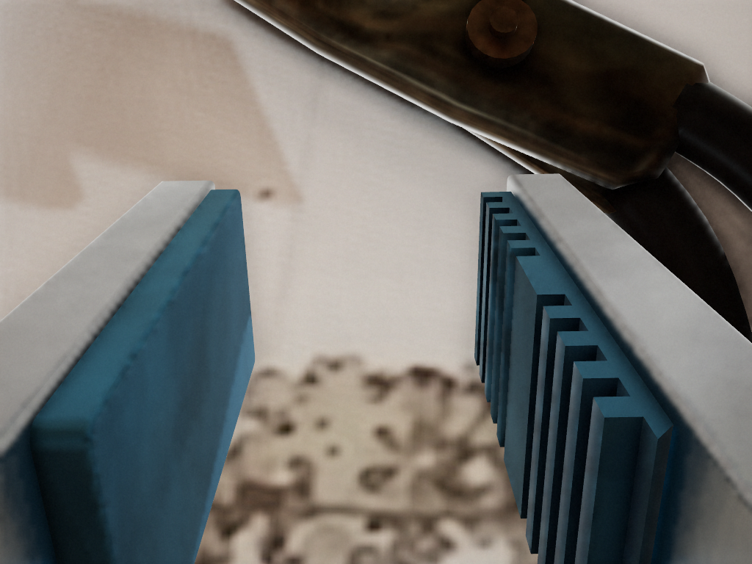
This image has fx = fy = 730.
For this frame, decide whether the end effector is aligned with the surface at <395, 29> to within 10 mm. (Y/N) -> N.
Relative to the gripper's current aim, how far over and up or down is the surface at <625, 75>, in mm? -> Move 41 mm to the right and 18 mm up.
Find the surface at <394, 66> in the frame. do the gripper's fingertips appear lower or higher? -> The gripper's fingertips are lower in the frame.
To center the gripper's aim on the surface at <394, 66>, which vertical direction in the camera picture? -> That's a move up.
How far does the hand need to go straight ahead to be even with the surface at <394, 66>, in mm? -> 43 mm.
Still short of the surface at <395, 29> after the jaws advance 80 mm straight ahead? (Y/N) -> N.
